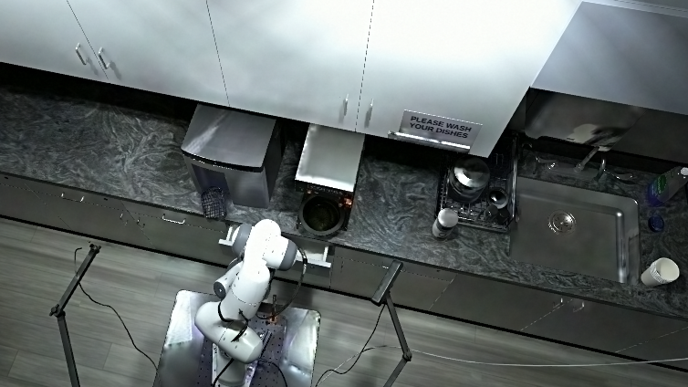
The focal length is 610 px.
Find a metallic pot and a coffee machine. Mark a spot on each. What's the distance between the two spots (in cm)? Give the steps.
Metallic pot: at (470, 169), depth ≈ 240.8 cm
Coffee machine: at (334, 165), depth ≈ 219.3 cm
Offset in the image plane ≈ 55.1 cm
Depth offset = 240.8 - 219.3 = 21.5 cm
Total distance = √(offset in the image plane² + depth offset²) = √(55.1² + 21.5²) = 59.1 cm
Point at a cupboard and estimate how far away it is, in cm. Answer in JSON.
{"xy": [111, 221], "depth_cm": 301.5}
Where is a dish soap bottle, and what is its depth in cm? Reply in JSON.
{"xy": [669, 187], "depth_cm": 243.2}
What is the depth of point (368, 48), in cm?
179.4
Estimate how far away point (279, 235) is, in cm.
205.6
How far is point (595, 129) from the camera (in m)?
2.102
